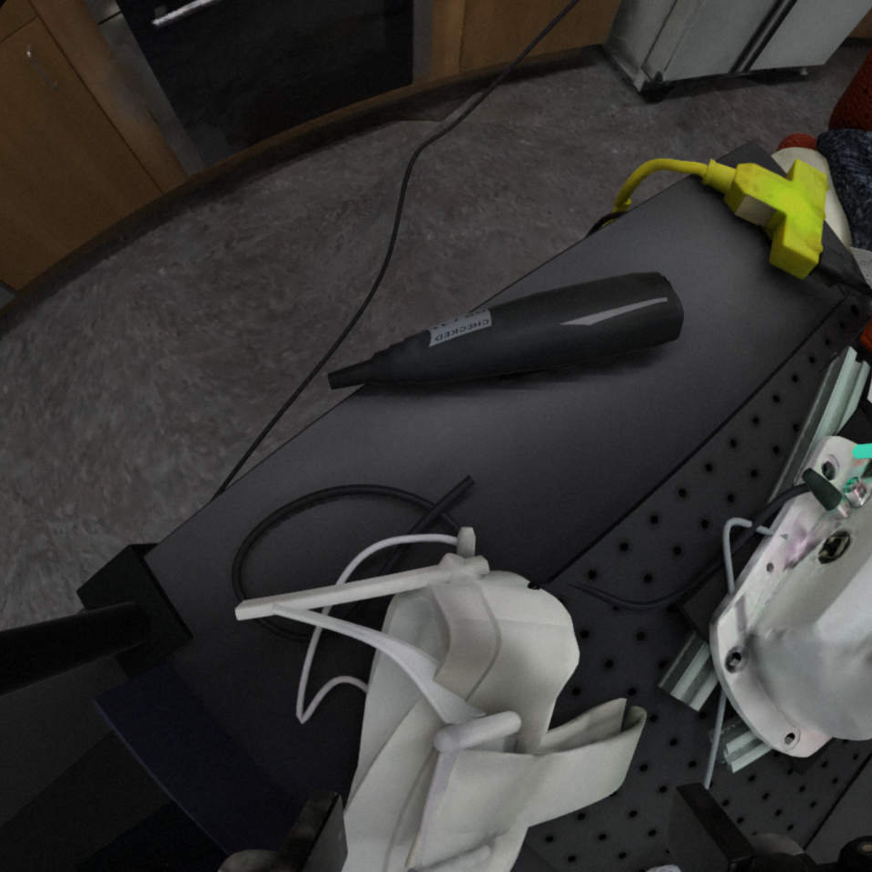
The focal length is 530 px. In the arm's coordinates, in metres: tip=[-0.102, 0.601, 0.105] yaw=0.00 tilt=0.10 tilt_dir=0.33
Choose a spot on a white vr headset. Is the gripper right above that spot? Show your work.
White vr headset: pixel (479, 769)
Where the gripper would land: (489, 737)
Error right in the picture ≈ -0.004 m
Error up in the picture ≈ -0.012 m
Picture right, in the arm's axes = (cos(yaw), sin(yaw)) = (cos(0.00), sin(0.00)) = (1.000, 0.000)
Picture up, in the arm's axes = (-sin(yaw), cos(yaw)) = (0.000, 1.000)
Move = error right * picture right + error up * picture up = -0.004 * (1.000, 0.000) + (-0.012) * (0.000, 1.000) = (-0.004, -0.012) m
Goal = tip + move = (-0.102, 0.601) + (-0.004, -0.012) = (-0.106, 0.589) m
Distance to move = sqrt((-0.004)^2 + (-0.012)^2) = 0.013 m
Lined up (within 0.02 m)? 0.013 < 0.02, so yes
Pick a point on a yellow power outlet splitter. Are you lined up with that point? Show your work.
Yellow power outlet splitter: pixel (792, 242)
Where the gripper would land: (489, 737)
Error right in the picture ≈ 0.231 m
Error up in the picture ≈ 0.269 m
Picture right, in the arm's axes = (cos(yaw), sin(yaw)) = (cos(0.00), sin(0.00)) = (1.000, 0.000)
Picture up, in the arm's axes = (-sin(yaw), cos(yaw)) = (0.000, 1.000)
Move = error right * picture right + error up * picture up = 0.231 * (1.000, 0.000) + 0.269 * (0.000, 1.000) = (0.231, 0.269) m
Goal = tip + move = (-0.102, 0.601) + (0.231, 0.269) = (0.129, 0.870) m
Distance to move = sqrt(0.231^2 + 0.269^2) = 0.355 m
Lined up (within 0.02 m)? 0.355 >= 0.02, so no
